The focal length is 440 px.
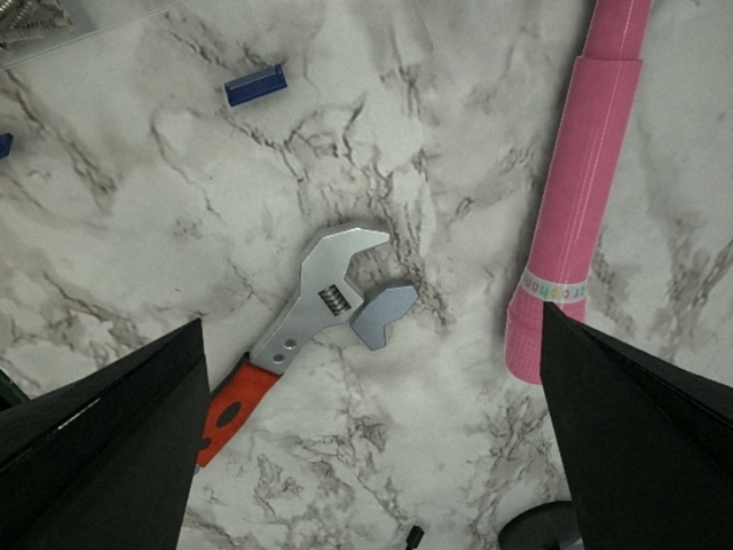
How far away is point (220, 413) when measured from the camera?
0.302 meters

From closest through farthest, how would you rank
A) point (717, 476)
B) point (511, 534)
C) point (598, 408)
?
point (717, 476), point (598, 408), point (511, 534)

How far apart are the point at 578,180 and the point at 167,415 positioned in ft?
0.749

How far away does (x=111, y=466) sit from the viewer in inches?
2.01

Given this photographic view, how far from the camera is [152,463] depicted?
0.200 feet

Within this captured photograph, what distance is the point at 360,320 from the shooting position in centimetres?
28.5

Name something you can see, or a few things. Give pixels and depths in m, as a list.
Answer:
- pink microphone (596, 102): 0.214 m
- red adjustable wrench (322, 279): 0.261 m

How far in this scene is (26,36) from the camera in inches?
6.77

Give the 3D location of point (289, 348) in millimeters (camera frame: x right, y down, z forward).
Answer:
(-50, 48, 286)

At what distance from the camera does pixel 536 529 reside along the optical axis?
486 mm

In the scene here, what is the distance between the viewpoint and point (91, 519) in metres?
0.047

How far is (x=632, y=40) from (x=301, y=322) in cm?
22.4

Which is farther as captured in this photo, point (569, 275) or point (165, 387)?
point (569, 275)

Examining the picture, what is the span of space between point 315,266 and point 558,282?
142mm

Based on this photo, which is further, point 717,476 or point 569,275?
point 569,275

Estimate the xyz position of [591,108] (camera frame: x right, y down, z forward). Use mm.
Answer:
(109, -81, 215)

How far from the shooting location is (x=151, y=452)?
6.1 cm

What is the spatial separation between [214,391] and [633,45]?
307mm
